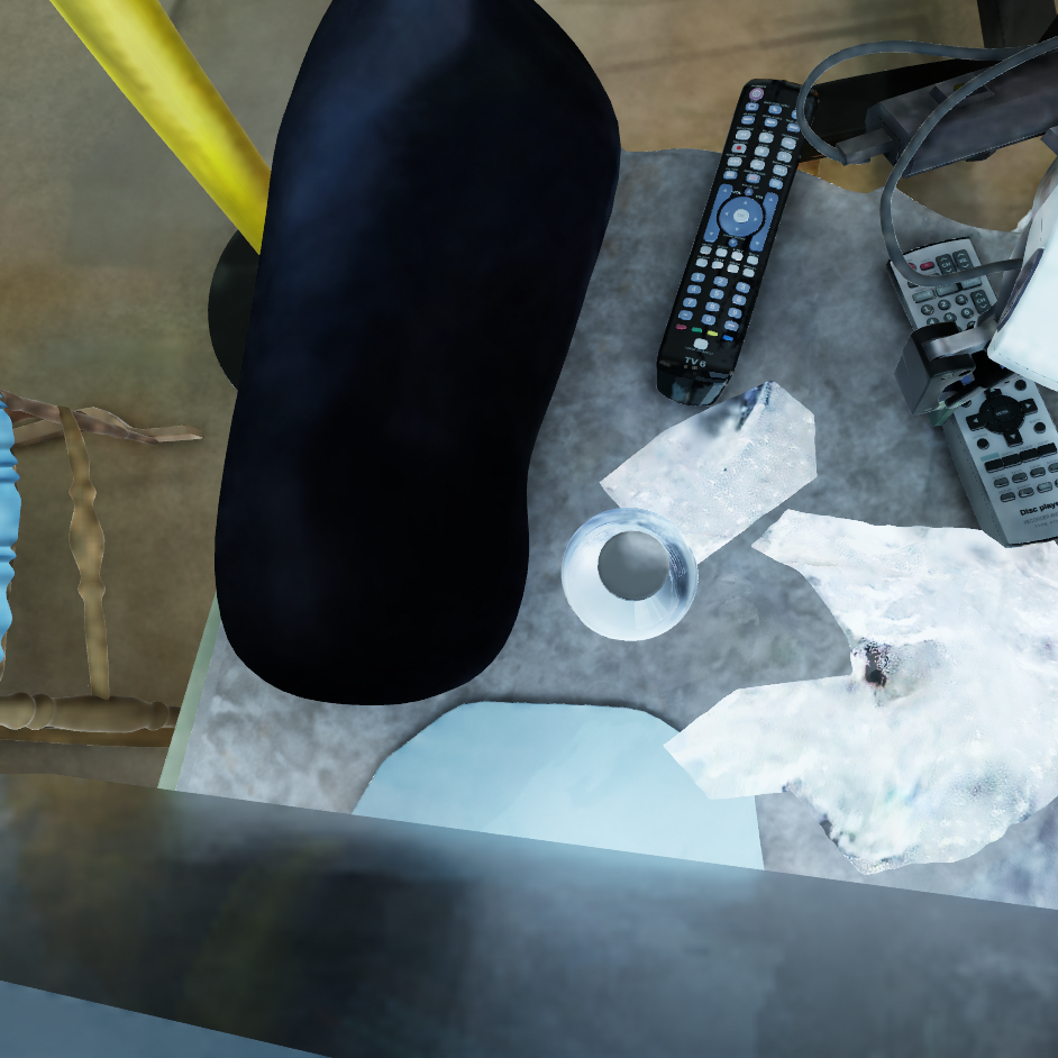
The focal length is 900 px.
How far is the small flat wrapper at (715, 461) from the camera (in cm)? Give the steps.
Real size: about 7.5 cm
Endpoints: (685, 420), (757, 518)
Size in the image = sqrt((757 - 685)^2 + (518 - 420)^2) = 122 px
Distance from the camera = focal length * real size / size in the image = 900 * 7.5 / 122 = 55.3 cm
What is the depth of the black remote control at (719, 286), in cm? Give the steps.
Real size: about 21.5 cm
Endpoints: (683, 404), (784, 79)
Size in the image = sqrt((784 - 683)^2 + (404 - 79)^2) = 340 px
Distance from the camera = focal length * real size / size in the image = 900 * 21.5 / 340 = 56.9 cm
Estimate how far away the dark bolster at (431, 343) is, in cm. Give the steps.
Real size: about 16.9 cm
Endpoints: (251, 306), (561, 370)
Size in the image = sqrt((561 - 251)^2 + (370 - 306)^2) = 317 px
Distance from the camera = focal length * real size / size in the image = 900 * 16.9 / 317 = 48.0 cm
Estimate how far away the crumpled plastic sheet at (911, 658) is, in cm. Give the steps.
Real size: about 20.0 cm
Endpoints: (831, 841), (969, 529)
Size in the image = sqrt((969 - 831)^2 + (841 - 529)^2) = 341 px
Distance from the camera = focal length * real size / size in the image = 900 * 20.0 / 341 = 52.8 cm
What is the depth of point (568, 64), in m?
0.471
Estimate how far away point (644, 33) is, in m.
1.217
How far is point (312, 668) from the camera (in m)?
0.439
